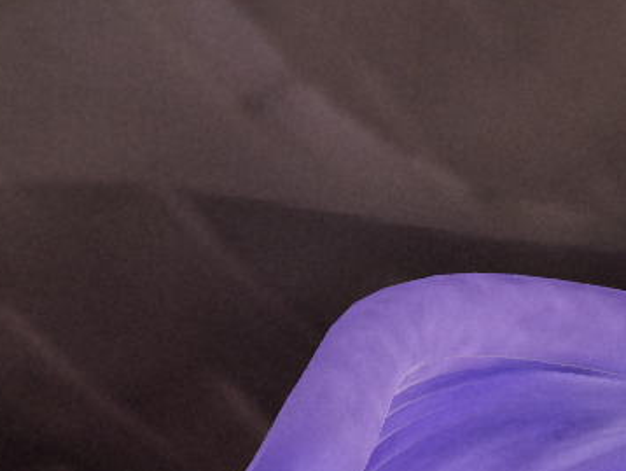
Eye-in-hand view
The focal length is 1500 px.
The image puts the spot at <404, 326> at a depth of 11.4cm.
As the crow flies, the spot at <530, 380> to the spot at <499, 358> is 0.7cm.
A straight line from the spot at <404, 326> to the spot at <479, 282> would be 1.2cm long.
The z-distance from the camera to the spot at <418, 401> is 13.0cm.
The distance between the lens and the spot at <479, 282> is 12.3cm.
